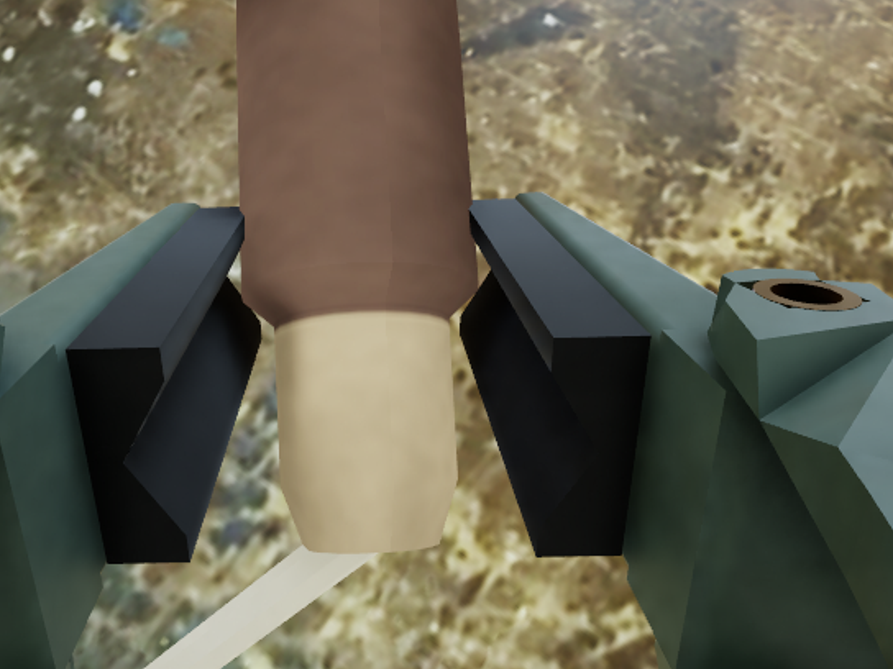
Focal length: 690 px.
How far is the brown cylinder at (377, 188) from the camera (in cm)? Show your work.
Real size ≈ 3.2 cm
Endpoints: (239, 191), (470, 187)
Size in the image = sqrt((470 - 239)^2 + (191 - 187)^2) = 231 px
Distance = focal length * real size / size in the image = 690 * 3.2 / 231 = 9.6 cm
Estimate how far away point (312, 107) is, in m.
0.088
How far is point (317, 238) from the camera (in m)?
0.084
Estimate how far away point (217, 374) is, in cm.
8.3
